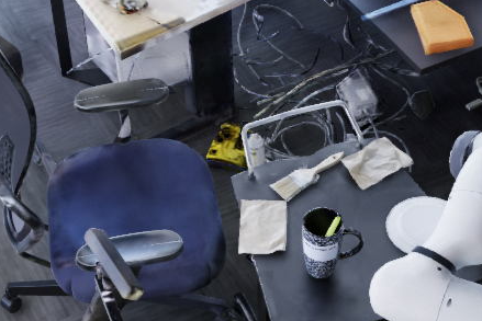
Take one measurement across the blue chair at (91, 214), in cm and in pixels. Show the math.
Real size ≈ 56.9 cm
Edge pixels: (8, 238), (212, 181)
Apparent size = √((212 - 8)² + (238 - 181)²) = 212 px
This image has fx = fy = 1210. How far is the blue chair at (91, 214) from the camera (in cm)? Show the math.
Distance from the camera = focal length × real size / apparent size = 1210 × 56.9 / 212 = 324.8 cm
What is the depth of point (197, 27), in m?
3.76
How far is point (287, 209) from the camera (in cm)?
281.1
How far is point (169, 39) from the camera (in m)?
3.79
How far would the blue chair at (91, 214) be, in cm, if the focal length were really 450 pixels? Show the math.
Distance from the camera = focal length × real size / apparent size = 450 × 56.9 / 212 = 120.8 cm
